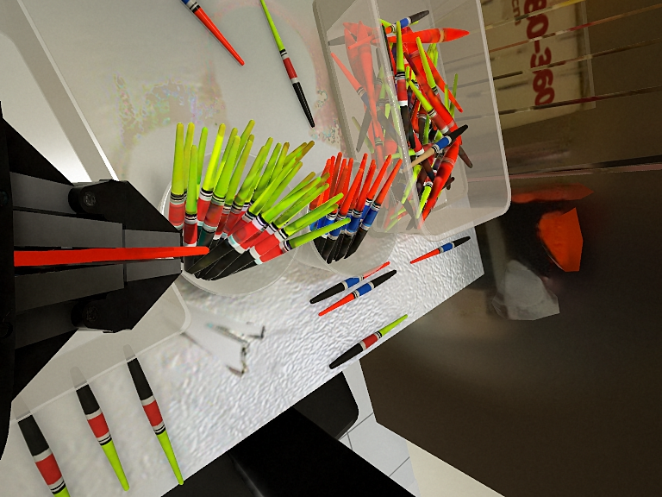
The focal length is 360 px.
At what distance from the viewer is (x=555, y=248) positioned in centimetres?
64.3

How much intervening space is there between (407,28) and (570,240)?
18.09 inches

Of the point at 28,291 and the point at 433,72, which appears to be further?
the point at 433,72

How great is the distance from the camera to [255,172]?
0.839 feet

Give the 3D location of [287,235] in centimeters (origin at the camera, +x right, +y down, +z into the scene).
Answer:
(-3.4, -1.0, 27.7)

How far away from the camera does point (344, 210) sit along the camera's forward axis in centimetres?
31.6

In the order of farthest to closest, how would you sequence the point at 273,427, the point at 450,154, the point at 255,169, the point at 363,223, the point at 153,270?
the point at 273,427 → the point at 450,154 → the point at 363,223 → the point at 255,169 → the point at 153,270

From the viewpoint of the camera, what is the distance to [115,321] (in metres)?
0.12

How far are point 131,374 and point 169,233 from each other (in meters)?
0.18

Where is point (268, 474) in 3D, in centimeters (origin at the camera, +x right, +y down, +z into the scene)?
(-10.9, 39.2, 62.7)

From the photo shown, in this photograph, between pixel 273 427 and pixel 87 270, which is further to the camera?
pixel 273 427

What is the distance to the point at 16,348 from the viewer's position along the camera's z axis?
0.283 feet

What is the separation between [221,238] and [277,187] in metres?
0.06

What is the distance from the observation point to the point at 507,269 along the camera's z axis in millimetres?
740

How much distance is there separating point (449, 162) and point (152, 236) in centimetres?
34.3

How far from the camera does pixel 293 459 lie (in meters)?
0.64

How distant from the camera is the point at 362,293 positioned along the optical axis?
0.40m
